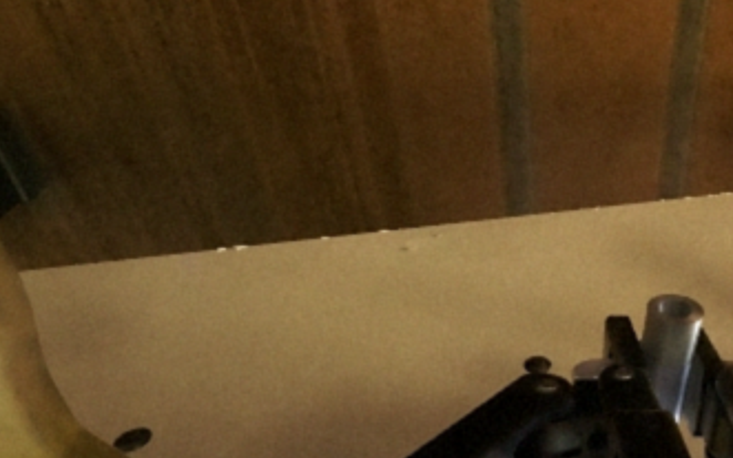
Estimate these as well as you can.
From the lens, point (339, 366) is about 26 cm away.
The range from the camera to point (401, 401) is 23 cm.
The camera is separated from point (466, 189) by 98 cm.
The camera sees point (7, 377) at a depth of 11 cm.
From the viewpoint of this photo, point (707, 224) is 33 cm away.
